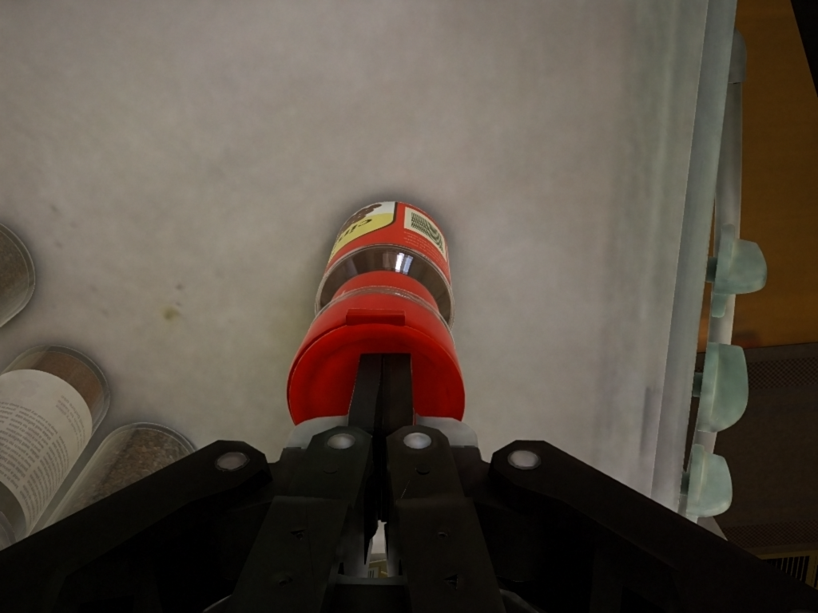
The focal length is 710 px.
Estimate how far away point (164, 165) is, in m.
0.26
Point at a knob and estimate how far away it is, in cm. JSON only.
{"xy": [701, 484], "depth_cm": 41.7}
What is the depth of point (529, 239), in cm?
27.5
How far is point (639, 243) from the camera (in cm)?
27.7
